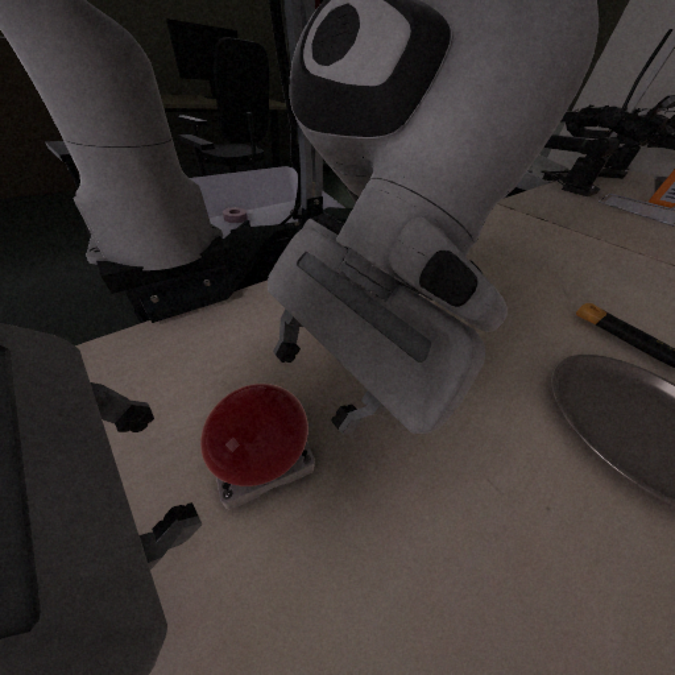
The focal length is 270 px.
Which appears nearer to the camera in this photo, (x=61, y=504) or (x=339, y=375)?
(x=61, y=504)

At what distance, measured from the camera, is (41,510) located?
0.353ft

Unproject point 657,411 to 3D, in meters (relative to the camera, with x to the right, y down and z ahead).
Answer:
(0.402, 0.094, 0.343)

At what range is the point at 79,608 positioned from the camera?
0.309ft

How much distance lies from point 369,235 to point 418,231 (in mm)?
30

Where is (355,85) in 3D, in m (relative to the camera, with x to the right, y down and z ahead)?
(0.010, -0.145, 0.157)

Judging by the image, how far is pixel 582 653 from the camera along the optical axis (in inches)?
7.46

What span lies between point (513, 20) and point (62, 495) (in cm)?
30.6

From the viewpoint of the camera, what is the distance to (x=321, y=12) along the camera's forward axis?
166 mm

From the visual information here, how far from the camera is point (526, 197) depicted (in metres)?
0.98

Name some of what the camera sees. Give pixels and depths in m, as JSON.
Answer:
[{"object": "red button", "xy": [252, 444], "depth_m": 0.207}]

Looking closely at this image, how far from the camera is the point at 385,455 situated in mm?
277

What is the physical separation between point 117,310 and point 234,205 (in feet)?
3.89

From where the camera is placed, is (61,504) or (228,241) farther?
(228,241)

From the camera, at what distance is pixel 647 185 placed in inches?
50.99

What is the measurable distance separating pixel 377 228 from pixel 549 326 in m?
0.43

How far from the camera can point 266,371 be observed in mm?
341

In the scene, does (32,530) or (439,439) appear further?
(439,439)
